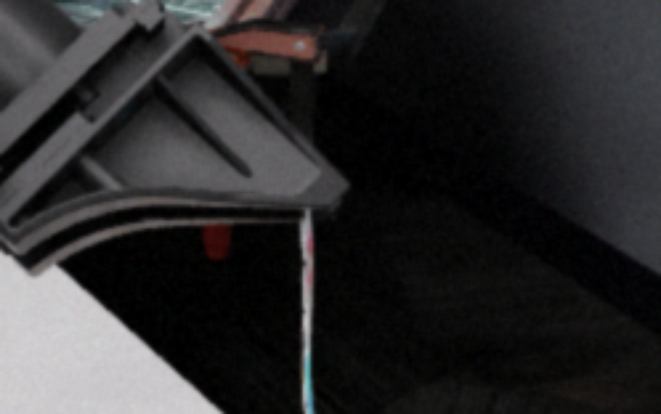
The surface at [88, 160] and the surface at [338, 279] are 165 centimetres apart.
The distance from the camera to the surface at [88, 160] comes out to 40 centimetres.
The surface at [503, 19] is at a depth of 194 centimetres.
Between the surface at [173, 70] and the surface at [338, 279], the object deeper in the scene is the surface at [338, 279].
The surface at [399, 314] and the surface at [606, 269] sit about 35 centimetres from each other.
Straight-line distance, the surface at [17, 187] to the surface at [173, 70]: 7 centimetres.
